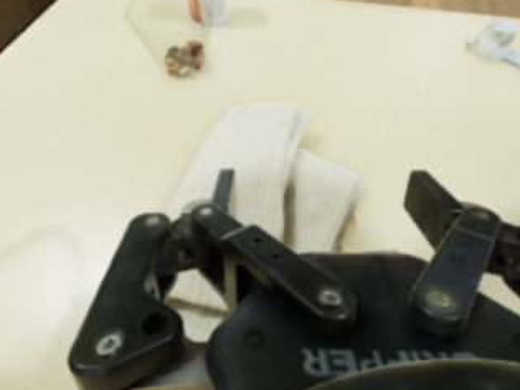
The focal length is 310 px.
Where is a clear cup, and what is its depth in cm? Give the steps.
Pixel: (187, 35)
Edges: (134, 32), (209, 32)
Size in the image = 209 - 134 = 75 px
Real size ~ 7.1 cm
Depth = focal length * real size / size in the image = 310 * 7.1 / 75 = 29.3 cm
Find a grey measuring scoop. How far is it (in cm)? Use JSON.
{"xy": [502, 37], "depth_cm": 34.1}
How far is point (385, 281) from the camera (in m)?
0.09
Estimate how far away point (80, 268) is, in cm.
24.0
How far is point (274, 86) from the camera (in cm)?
34.4
